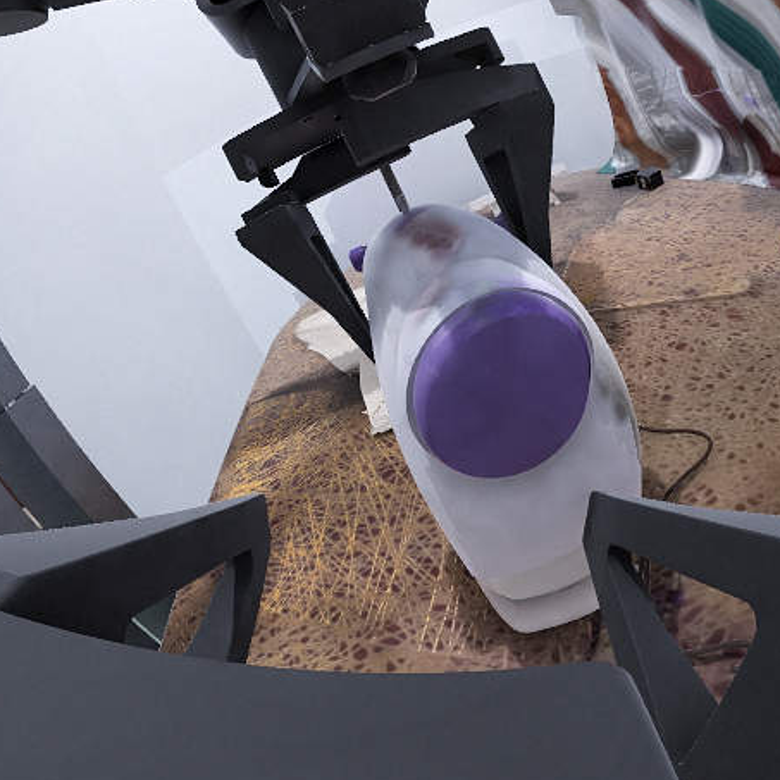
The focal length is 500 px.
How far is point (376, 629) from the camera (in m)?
0.26
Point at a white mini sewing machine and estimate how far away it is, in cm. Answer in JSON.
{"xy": [495, 381], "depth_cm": 12.8}
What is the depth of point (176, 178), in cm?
110.7
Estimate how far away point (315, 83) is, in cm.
13.4
